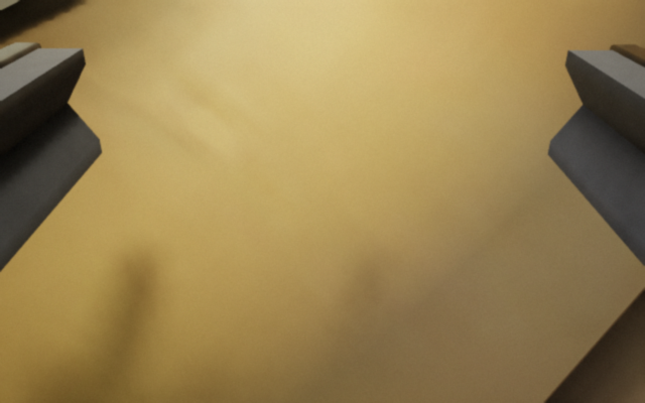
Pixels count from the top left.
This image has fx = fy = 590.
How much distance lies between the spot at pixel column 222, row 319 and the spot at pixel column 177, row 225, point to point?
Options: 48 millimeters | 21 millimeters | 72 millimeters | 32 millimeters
48 millimeters

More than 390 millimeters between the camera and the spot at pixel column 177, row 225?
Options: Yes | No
No

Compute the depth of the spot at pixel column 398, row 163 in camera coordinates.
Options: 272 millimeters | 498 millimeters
272 millimeters

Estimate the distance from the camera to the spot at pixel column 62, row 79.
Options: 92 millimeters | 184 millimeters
92 millimeters

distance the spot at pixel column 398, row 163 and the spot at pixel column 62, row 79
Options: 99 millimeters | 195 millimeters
195 millimeters

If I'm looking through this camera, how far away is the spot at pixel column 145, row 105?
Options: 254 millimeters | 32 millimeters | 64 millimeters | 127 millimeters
254 millimeters

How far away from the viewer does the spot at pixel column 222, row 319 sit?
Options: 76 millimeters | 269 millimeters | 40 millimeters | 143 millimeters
269 millimeters

